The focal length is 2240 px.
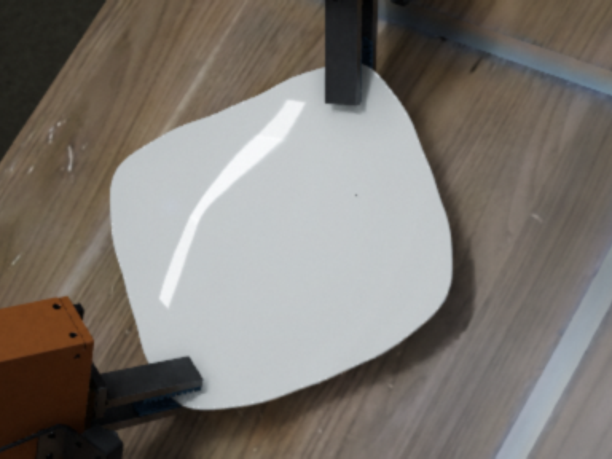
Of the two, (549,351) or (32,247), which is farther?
(32,247)

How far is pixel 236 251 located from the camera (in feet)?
4.835

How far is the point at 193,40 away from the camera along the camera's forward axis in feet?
5.245

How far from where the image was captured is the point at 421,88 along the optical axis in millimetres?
1507

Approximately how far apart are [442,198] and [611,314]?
0.148 metres

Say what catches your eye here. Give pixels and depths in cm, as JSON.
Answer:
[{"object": "white plate", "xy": [246, 284], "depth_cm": 146.2}]

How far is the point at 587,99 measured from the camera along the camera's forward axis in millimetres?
1455

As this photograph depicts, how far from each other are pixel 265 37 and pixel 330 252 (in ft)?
0.656

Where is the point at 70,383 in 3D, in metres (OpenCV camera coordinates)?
(-0.141, 0.093, 1.350)

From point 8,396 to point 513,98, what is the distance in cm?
39.2

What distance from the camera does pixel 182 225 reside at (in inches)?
58.68

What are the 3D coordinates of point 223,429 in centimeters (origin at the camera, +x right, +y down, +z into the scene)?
(-5.3, 12.9, 144.3)

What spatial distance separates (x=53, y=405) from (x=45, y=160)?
0.955 feet

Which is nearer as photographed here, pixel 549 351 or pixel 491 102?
pixel 549 351

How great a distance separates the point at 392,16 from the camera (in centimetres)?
154.3

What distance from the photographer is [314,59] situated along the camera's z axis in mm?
1551

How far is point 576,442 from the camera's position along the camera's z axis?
53.09 inches

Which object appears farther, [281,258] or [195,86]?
[195,86]
